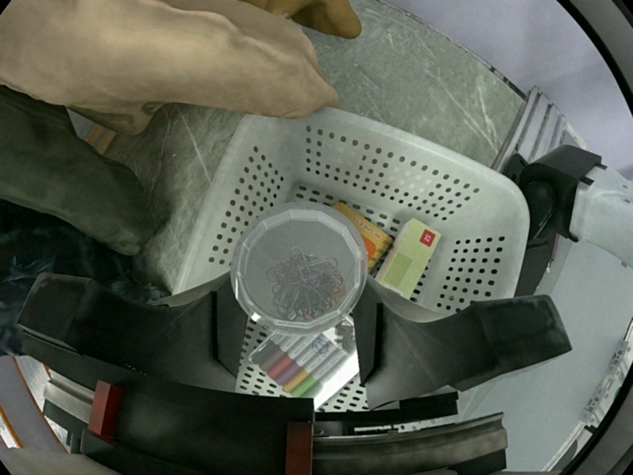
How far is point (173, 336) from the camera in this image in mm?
62

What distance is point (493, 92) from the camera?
1.027ft

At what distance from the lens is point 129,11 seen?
0.211 feet

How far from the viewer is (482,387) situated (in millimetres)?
271

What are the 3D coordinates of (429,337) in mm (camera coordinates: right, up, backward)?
(24, -21, -51)

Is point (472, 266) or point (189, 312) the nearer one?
point (189, 312)

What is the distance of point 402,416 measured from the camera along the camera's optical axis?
0.064 metres

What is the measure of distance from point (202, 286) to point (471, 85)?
0.438 m

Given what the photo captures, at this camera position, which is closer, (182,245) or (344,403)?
(344,403)

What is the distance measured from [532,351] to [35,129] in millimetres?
243

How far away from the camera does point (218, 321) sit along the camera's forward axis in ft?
0.301

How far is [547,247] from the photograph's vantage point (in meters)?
0.280

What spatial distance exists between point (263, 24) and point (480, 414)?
1.541 feet

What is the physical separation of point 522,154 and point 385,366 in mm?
396

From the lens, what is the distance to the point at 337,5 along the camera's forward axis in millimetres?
194

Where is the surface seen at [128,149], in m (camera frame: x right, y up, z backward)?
(-0.287, 0.134, -0.322)
